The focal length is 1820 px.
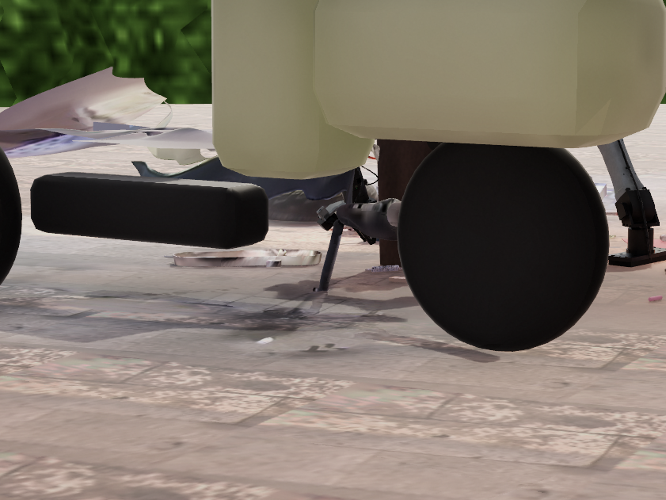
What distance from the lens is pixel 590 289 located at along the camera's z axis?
10.399ft

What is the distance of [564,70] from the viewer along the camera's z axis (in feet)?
9.860

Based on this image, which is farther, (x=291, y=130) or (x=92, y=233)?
(x=92, y=233)

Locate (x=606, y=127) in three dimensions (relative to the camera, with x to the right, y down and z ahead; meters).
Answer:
(0.459, -0.205, 3.052)

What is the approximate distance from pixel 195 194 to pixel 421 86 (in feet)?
1.959

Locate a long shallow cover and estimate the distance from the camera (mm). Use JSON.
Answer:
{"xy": [263, 256], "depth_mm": 4440}

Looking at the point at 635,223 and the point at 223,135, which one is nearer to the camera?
the point at 223,135

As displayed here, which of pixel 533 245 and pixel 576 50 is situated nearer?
pixel 576 50

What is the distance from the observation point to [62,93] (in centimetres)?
409.8

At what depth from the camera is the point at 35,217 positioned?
3753mm

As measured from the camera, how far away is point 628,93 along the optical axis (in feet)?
10.003

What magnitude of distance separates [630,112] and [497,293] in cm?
40.7

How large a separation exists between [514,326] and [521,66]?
0.482 metres

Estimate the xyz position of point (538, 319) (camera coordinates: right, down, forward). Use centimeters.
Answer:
(36.1, 12.3, 320.1)

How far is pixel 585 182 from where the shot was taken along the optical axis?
3161 mm

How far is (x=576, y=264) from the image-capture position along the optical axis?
3151 mm

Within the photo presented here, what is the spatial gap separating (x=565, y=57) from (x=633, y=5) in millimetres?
158

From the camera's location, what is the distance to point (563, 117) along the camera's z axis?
3.030m
